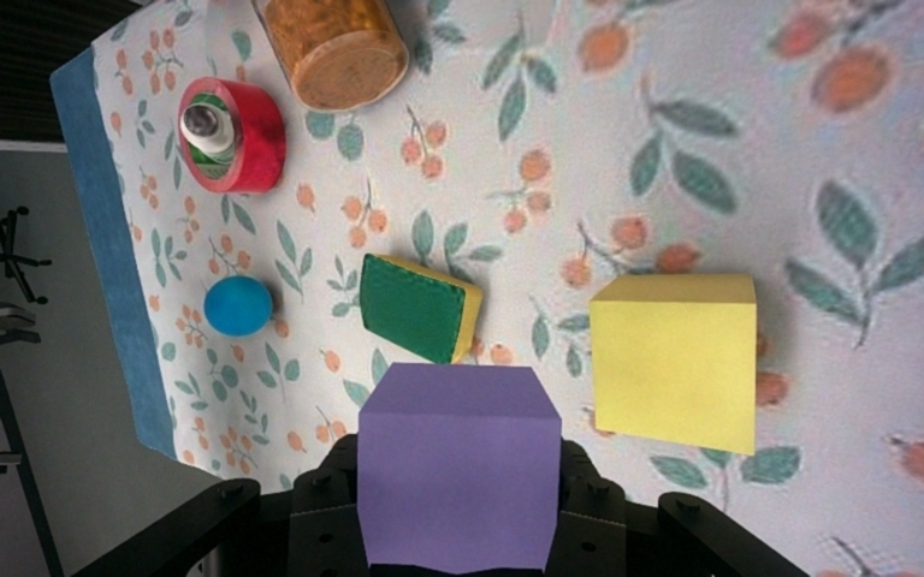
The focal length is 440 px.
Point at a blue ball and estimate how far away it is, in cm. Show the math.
Pixel: (247, 297)
Opposite edges: (237, 275), (237, 336)
Apparent size = 336 - 275 = 61 px
True size: about 6.0 cm
Depth = focal length * true size / apparent size = 440 * 6.0 / 61 = 43.3 cm
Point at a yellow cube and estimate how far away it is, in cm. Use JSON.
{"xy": [677, 350], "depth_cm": 20.3}
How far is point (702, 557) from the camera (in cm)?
8.5
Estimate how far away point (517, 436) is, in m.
0.108
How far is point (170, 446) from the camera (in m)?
0.686
